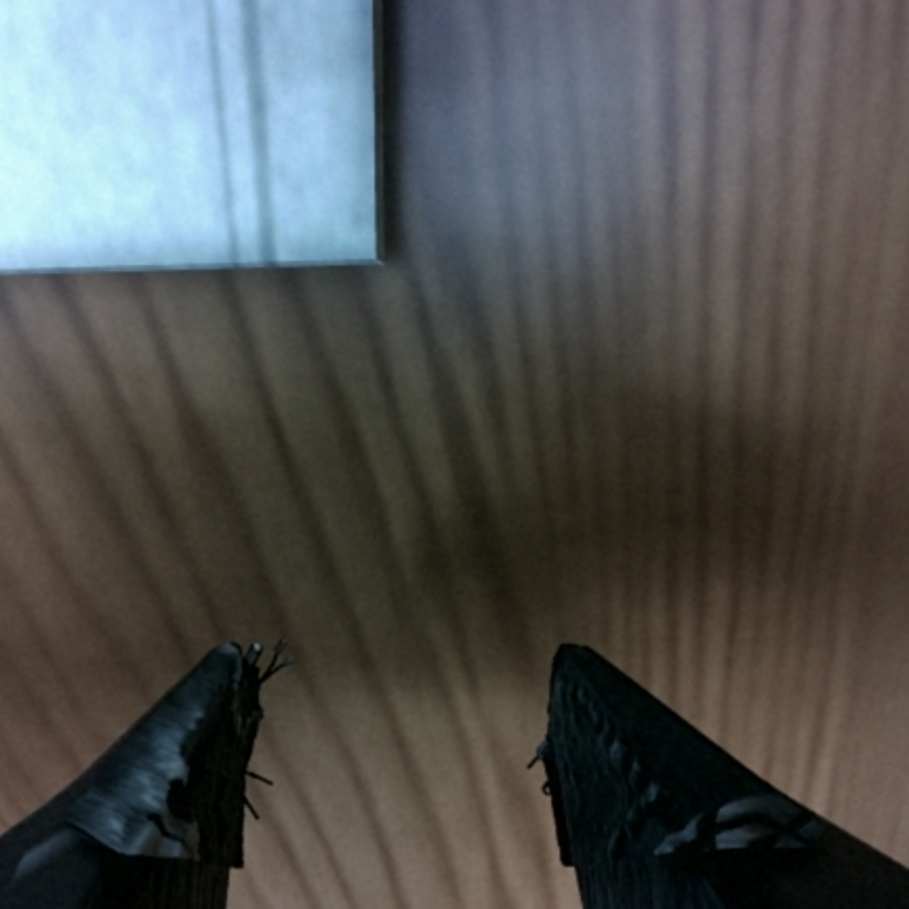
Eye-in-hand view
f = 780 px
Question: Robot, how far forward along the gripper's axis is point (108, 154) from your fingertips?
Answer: about 2.6 cm

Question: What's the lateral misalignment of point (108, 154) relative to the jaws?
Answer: 3.5 cm to the left

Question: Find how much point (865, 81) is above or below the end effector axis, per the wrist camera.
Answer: 6.7 cm up

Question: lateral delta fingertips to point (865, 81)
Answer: 5.7 cm to the right

